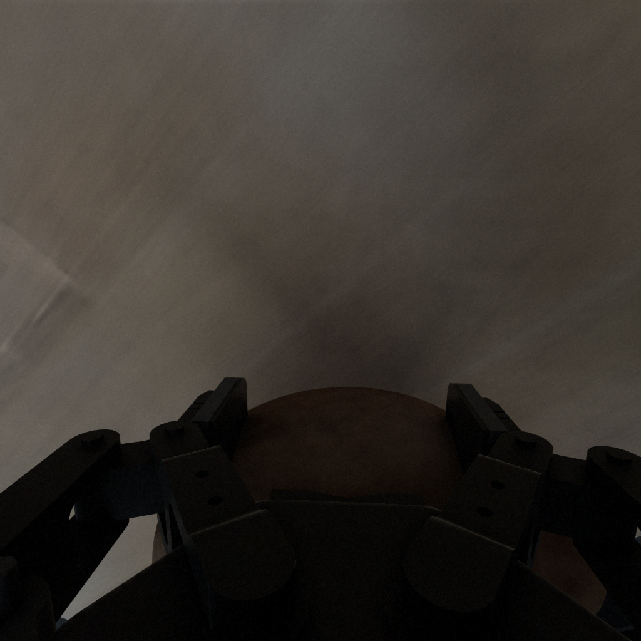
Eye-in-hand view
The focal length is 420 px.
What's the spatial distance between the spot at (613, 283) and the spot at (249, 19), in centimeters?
~21.3 cm
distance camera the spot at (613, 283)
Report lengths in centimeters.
~21.8 cm
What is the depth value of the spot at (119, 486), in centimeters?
~10.0 cm
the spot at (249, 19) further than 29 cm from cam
no
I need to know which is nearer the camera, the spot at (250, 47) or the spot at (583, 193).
the spot at (250, 47)
